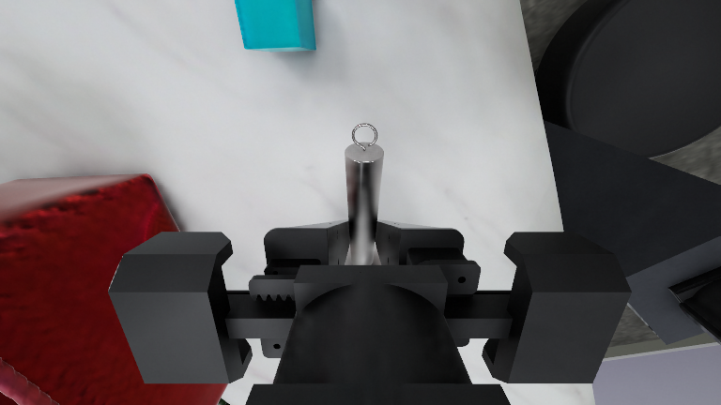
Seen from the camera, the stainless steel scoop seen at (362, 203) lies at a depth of 14.2 cm.
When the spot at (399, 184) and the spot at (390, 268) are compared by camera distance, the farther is the spot at (399, 184).
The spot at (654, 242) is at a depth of 27.7 cm.
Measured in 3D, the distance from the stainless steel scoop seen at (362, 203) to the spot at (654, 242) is 35.1 cm.
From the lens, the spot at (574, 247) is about 9.5 cm away.
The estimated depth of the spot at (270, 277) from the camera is 9.9 cm.
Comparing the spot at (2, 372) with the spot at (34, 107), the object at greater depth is the spot at (34, 107).
